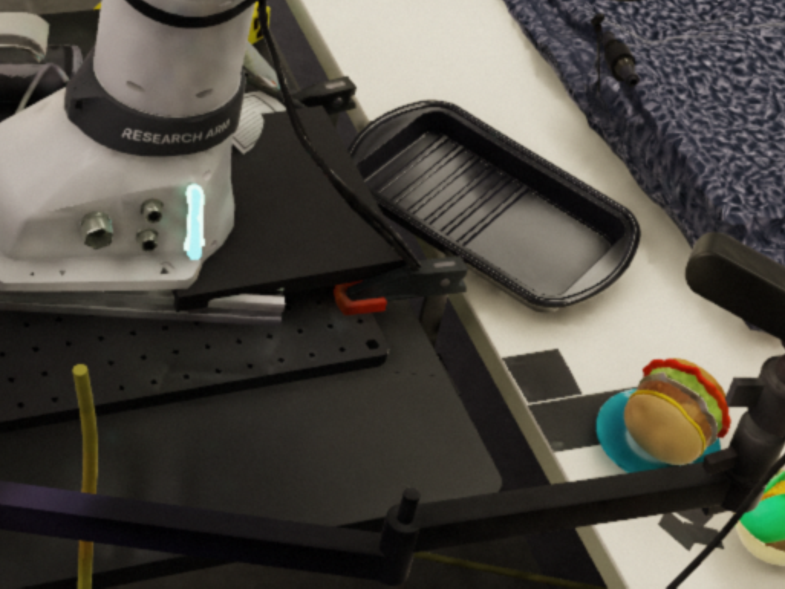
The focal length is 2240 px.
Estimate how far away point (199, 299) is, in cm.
169.5
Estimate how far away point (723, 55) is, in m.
2.006
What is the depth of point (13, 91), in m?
1.866
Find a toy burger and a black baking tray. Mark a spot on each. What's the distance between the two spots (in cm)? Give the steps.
Toy burger: pixel (660, 421), depth ≈ 168.3 cm
Black baking tray: pixel (495, 211), depth ≈ 191.6 cm
Difference in the image plane ≈ 18.2 cm
Depth difference = 191.6 − 168.3 = 23.3 cm
Total distance = √(difference in the image plane² + depth difference²) = √(18.2² + 23.3²) = 29.6 cm
